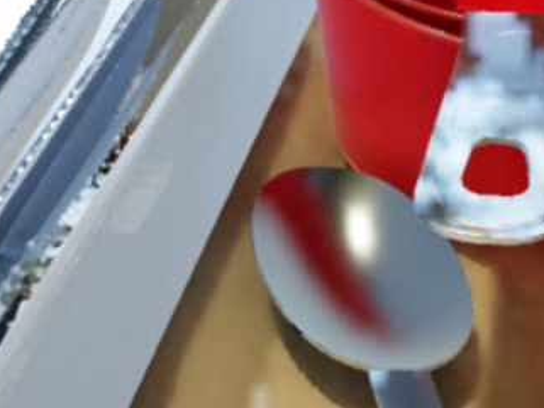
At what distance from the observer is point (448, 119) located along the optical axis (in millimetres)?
151

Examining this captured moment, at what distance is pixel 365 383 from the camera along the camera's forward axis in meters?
0.18

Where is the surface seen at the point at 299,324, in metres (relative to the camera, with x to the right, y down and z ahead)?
(0.004, 0.019, 0.172)

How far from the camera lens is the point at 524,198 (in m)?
0.14

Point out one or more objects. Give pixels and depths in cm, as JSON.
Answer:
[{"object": "metal spoon", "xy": [316, 270], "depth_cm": 19.7}]

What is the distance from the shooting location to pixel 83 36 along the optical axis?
24.0 centimetres

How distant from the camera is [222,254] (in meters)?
0.20

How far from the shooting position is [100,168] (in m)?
0.19

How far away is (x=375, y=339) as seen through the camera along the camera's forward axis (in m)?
0.18

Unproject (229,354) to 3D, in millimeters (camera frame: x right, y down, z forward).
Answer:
(-7, 25, 180)

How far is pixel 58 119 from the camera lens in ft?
0.61
